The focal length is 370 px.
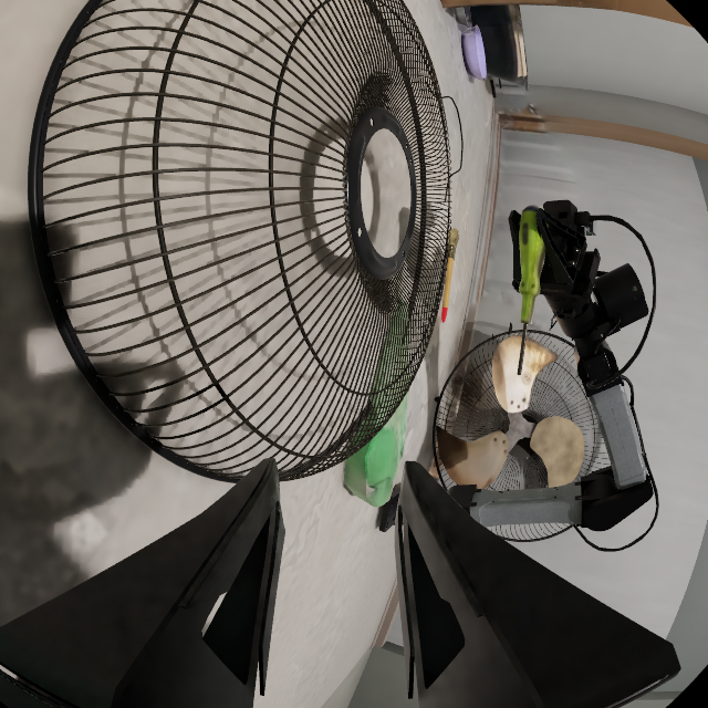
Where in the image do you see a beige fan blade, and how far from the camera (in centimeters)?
(550, 439), 84.4 centimeters

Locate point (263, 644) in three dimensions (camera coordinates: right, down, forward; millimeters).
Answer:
(-21, 68, 64)

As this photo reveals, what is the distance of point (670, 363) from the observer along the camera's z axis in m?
0.81

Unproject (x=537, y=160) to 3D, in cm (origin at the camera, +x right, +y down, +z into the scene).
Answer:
(71.1, -75.0, 116.0)

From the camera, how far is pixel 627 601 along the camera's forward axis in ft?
2.18

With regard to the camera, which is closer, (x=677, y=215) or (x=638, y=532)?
(x=638, y=532)

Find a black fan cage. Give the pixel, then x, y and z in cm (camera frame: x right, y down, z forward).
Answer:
[376,95], at (1.8, -20.6, 24.1)

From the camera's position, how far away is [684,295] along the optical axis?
2.717ft

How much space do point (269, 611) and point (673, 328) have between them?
1.27 metres

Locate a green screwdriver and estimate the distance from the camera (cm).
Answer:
[532,272], 33.6 cm

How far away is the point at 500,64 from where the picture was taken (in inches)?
32.54

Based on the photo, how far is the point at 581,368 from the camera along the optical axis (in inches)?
16.44

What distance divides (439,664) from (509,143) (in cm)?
161.5

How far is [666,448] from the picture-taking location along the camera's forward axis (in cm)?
75.4

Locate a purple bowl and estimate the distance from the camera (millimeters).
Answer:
(474,64), 692 millimeters

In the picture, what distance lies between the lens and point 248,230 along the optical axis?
14.5cm

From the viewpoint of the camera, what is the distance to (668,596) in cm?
60.8

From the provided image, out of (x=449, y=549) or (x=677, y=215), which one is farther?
(x=677, y=215)

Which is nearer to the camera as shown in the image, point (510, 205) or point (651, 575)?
point (651, 575)

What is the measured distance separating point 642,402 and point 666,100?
1375mm

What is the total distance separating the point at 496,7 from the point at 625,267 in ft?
2.92
